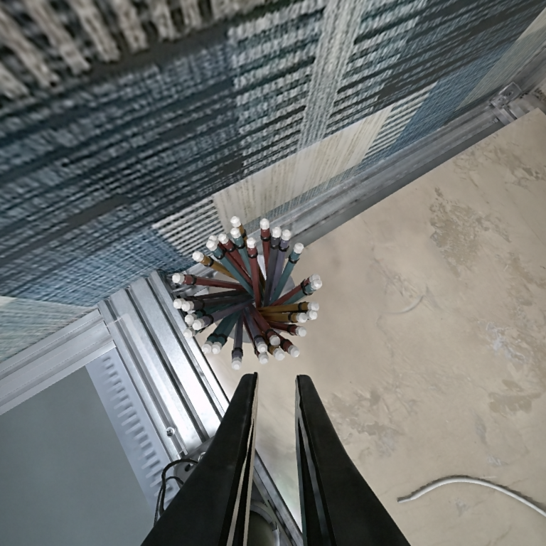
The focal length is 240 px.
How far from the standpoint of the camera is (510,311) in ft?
1.138

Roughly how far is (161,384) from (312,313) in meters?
0.253

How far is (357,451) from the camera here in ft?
0.991

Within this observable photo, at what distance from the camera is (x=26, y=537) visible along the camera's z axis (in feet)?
0.892

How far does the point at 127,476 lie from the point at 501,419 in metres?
0.474

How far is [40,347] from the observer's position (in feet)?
1.042

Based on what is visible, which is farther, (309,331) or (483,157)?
(483,157)

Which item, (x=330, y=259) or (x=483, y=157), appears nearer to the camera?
(x=330, y=259)

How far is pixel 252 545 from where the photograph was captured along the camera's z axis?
214mm

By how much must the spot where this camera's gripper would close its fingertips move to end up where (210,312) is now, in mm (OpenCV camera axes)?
(-51, -14, 96)

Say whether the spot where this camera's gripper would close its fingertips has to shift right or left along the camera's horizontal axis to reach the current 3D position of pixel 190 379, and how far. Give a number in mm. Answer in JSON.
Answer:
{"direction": "left", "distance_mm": 109}

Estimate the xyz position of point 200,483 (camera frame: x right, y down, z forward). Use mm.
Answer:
(-16, 46, 53)

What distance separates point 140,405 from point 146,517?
0.396ft

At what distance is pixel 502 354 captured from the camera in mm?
333

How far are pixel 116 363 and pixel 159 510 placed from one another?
0.170 metres

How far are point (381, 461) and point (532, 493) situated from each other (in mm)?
189

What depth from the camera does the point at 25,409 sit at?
0.979 ft

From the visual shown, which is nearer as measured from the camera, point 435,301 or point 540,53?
point 435,301

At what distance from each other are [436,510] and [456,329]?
22.0 centimetres

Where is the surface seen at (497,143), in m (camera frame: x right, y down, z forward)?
(0.379, -0.219, 0.410)

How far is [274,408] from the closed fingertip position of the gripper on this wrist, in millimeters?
248

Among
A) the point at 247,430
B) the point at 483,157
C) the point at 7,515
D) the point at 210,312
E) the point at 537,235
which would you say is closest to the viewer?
the point at 247,430

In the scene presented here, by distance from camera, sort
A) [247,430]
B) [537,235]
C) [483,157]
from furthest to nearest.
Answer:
1. [483,157]
2. [537,235]
3. [247,430]

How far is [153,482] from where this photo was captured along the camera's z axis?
28.7 centimetres

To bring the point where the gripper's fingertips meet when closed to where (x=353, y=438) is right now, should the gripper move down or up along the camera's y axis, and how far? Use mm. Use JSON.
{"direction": "down", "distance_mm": 162}

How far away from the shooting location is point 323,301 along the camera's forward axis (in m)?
0.341

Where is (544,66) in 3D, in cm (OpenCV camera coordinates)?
(46.3, -35.3, 41.4)
